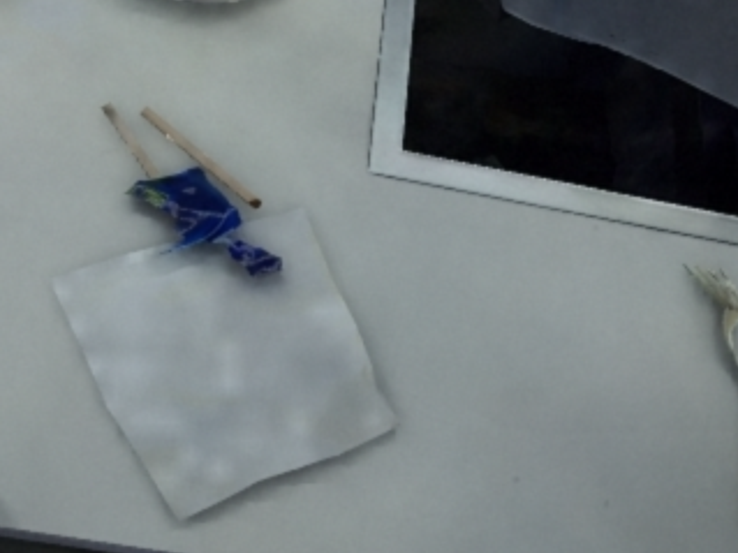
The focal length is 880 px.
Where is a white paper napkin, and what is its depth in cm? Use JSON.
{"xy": [202, 343], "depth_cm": 41.6}
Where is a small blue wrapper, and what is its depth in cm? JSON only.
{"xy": [190, 202], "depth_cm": 43.6}
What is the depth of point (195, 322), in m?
0.419
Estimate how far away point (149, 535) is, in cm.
38.6
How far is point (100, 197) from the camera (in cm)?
43.9
